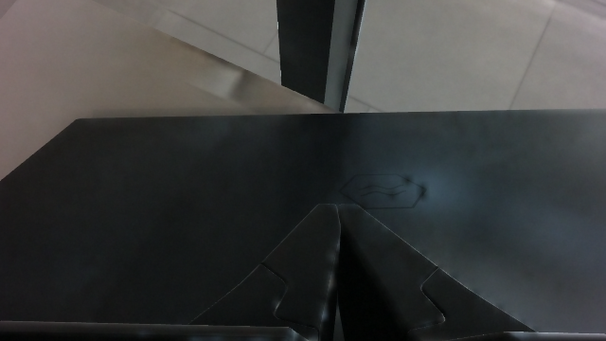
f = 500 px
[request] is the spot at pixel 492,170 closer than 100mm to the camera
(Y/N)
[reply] N.
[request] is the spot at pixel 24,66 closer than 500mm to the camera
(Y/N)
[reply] Y.
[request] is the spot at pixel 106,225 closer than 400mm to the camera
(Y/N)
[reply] Y.
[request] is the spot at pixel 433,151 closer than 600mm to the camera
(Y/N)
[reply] Y.
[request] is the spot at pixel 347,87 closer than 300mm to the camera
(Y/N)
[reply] N.
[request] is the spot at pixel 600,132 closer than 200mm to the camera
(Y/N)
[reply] N.
